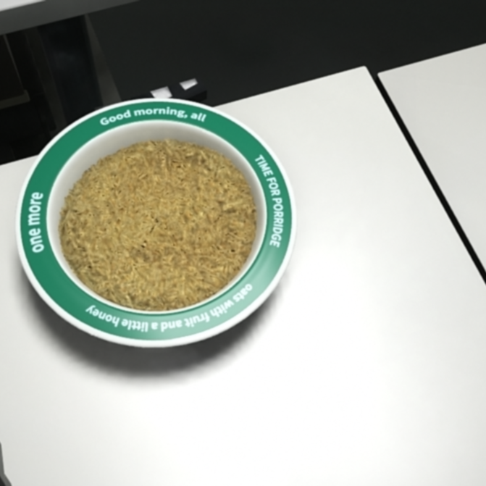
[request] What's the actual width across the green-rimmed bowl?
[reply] 16.6 cm
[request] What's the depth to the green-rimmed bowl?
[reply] 42.3 cm
